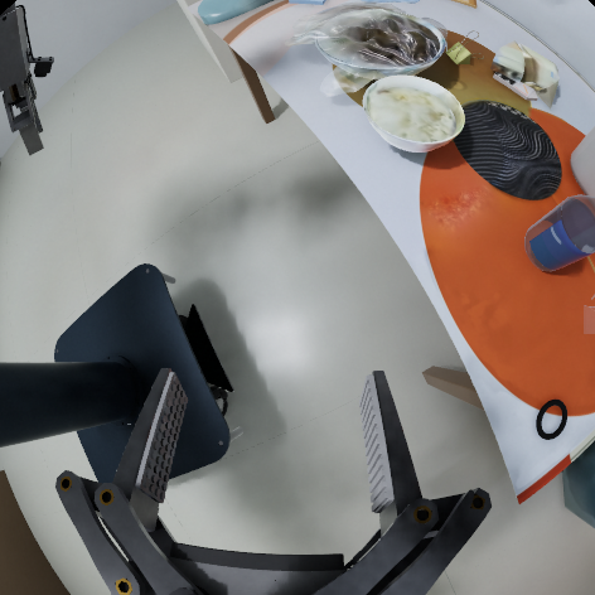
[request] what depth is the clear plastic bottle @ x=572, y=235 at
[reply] ~0.176 m
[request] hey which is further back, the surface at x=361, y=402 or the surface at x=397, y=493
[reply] the surface at x=361, y=402
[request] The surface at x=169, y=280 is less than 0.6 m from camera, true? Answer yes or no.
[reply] no
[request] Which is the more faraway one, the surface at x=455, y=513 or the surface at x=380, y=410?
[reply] the surface at x=380, y=410
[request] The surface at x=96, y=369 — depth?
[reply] ~0.548 m
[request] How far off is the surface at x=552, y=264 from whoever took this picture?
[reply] ~0.223 m
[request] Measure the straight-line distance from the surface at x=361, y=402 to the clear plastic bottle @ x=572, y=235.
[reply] ~0.239 m
